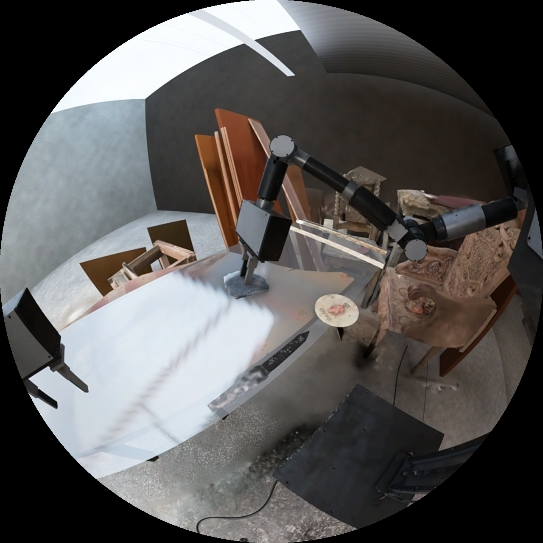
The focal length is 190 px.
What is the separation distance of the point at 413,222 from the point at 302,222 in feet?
1.523

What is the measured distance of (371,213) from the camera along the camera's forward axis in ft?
1.049

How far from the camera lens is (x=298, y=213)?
3.235ft

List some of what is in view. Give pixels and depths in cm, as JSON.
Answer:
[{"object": "dark pointed knife", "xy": [261, 372], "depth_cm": 25.4}, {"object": "long pale wooden strip", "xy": [342, 249], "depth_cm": 56.8}, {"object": "round cream disc", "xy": [341, 318], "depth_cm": 34.0}, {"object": "yellow wooden strip", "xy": [312, 225], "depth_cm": 73.0}, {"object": "brown plank", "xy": [295, 203], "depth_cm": 97.8}]

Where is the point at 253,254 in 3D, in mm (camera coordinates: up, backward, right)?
(32, -347, -34)

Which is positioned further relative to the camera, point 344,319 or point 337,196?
point 337,196

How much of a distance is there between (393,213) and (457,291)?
1.067m

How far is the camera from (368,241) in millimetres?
1502

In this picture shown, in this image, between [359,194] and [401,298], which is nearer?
[359,194]

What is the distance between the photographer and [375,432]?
43.8 cm

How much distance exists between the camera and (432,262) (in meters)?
0.969

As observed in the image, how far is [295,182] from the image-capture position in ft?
3.960

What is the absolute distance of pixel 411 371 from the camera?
91.3 cm

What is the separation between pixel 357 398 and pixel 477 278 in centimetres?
91.8

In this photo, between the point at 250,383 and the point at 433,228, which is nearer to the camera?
the point at 250,383

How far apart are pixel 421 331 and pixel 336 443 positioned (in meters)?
0.629

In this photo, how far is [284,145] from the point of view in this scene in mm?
299

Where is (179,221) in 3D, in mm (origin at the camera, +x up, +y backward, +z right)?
(432, -1450, -799)
